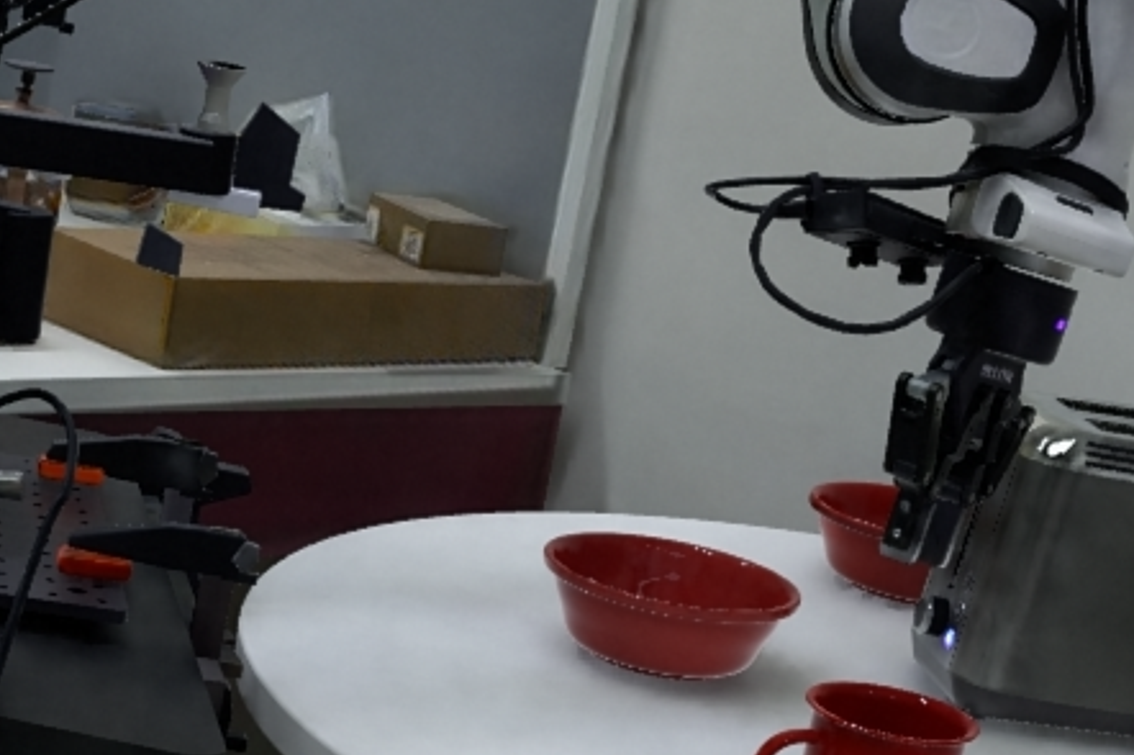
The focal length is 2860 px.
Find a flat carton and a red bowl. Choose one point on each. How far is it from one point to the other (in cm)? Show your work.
Flat carton: at (357, 324), depth ~ 252.8 cm
Red bowl: at (714, 635), depth ~ 174.2 cm
Offset across the image ~ 37.8 cm
Depth offset = 252.8 - 174.2 = 78.6 cm
Distance = sqrt(offset across the image**2 + depth offset**2) = sqrt(37.8**2 + 78.6**2) = 87.2 cm
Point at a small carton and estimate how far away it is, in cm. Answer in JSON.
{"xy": [391, 229], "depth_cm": 269.0}
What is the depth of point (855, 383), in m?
2.497
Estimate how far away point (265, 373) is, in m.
2.460
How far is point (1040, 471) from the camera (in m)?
1.759
